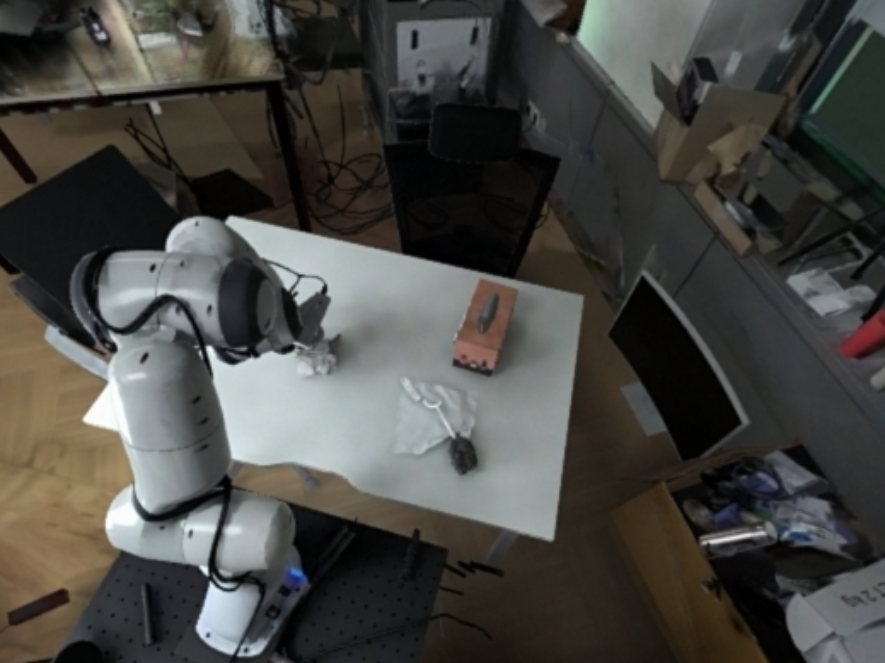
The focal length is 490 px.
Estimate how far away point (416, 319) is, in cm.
145.4
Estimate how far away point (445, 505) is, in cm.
117.1
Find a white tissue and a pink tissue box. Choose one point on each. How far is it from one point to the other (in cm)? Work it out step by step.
White tissue: at (411, 418), depth ≈ 128.2 cm
Pink tissue box: at (466, 355), depth ≈ 131.6 cm
Offset across the image ≈ 22.3 cm
Depth offset = 131.6 - 128.2 = 3.4 cm
Total distance = √(offset across the image² + depth offset²) = √(22.3² + 3.4²) = 22.6 cm
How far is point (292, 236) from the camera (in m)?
1.591
